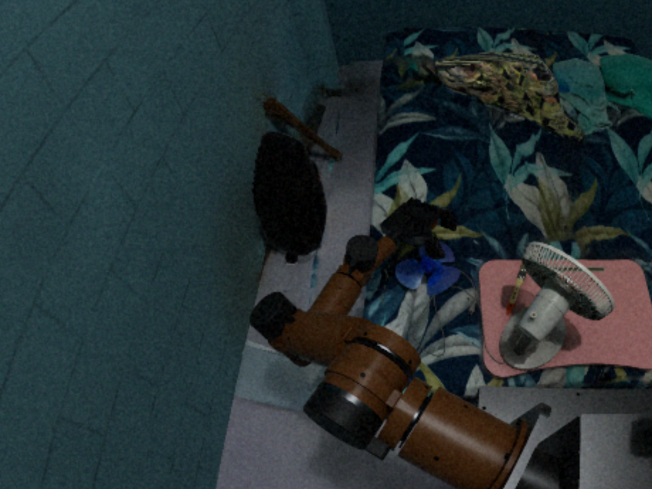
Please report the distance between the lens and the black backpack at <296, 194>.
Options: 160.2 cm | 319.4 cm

160.2 cm

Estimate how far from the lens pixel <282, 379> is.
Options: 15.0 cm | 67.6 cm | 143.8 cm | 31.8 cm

143.8 cm

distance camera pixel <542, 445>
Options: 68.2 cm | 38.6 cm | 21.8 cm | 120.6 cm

68.2 cm

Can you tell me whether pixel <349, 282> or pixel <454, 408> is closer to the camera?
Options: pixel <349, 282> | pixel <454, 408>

pixel <454, 408>

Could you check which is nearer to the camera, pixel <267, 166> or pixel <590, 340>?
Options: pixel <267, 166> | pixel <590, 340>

pixel <590, 340>

